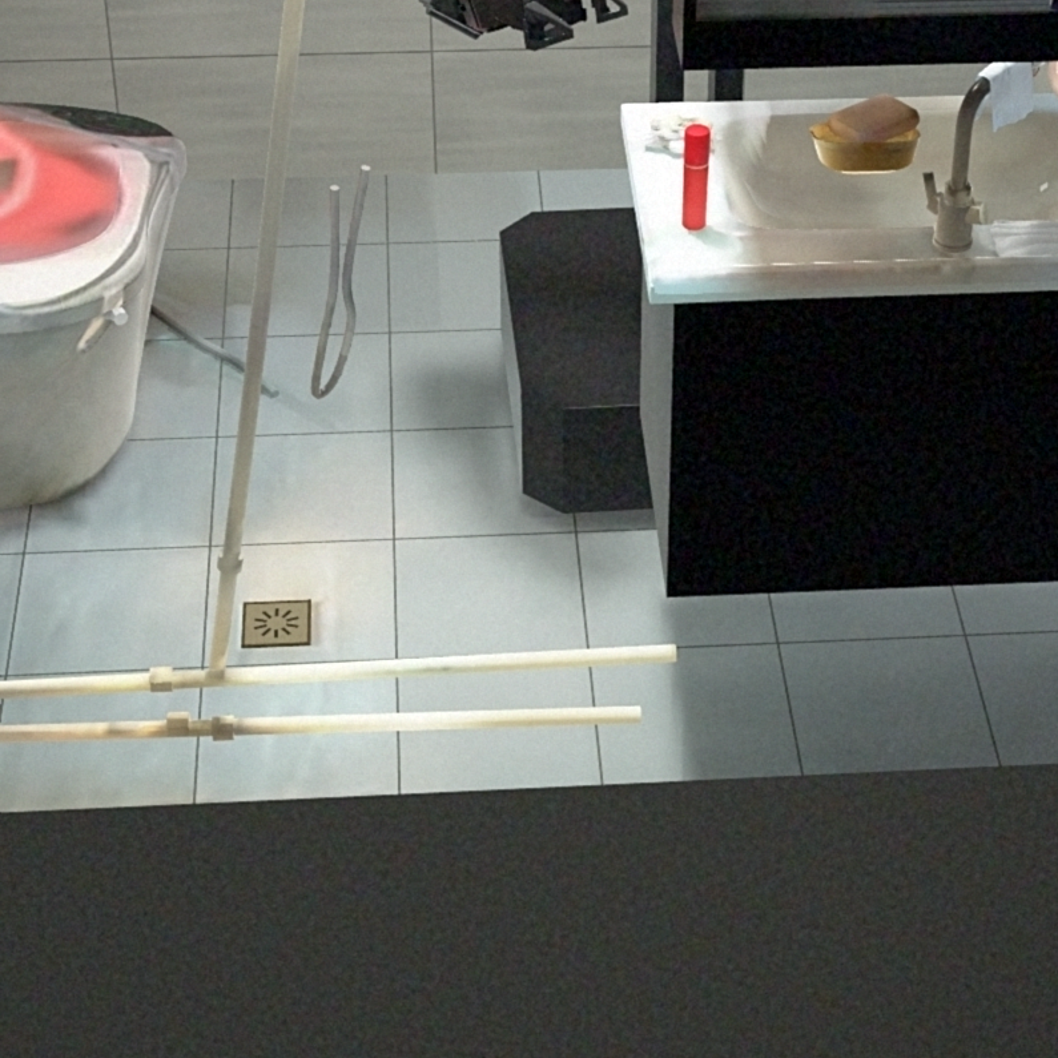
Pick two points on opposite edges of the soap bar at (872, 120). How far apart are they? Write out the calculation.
Physical size ≈ 10.4 cm
Edge pixels: (837, 135), (910, 106)
Size in the image = √((910 − 837)² + (135 − 106)²) = 79 px
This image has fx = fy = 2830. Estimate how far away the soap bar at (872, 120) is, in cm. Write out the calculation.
Depth = focal length × physical size ÷ size in the image = 2830 × 10.4 ÷ 79 = 372.6 cm
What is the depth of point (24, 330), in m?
4.337
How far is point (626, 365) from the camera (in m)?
4.585
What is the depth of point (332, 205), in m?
3.570
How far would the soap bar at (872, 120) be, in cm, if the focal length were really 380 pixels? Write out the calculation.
Depth = focal length × physical size ÷ size in the image = 380 × 10.4 ÷ 79 = 50.0 cm
